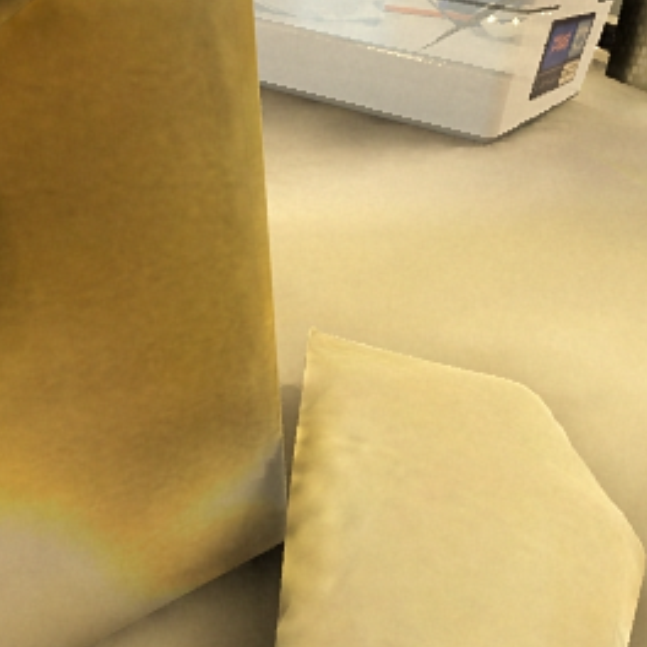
quick q: the spot at <82, 332> farther from cam than the clear plastic bin at <471, 8>?
No

Can you tell how far the spot at <275, 572> is from the camera in centimeters? Reply in plain English.
Its depth is about 11.0 cm.

What's the range from the camera to the spot at <177, 545> in centimeters? Reply in plain English.
The depth is 10.0 cm.

Can you see whether the spot at <74, 454> or the spot at <278, 275> is farther from the camera? Reply in plain English.
Farther: the spot at <278, 275>

Tell me the distance between the clear plastic bin at <471, 8> and the spot at <89, 626>. Measure in centimeters. Reply in plain English.
Close to 27.3 cm.

Range to the spot at <89, 626> in centimeters? Reply in plain English.
It's roughly 9.9 cm from the lens.

Estimate how far from the lens the spot at <224, 550> is. Measure in centimeters. Reply in plain English.
Estimated at 10.6 cm.

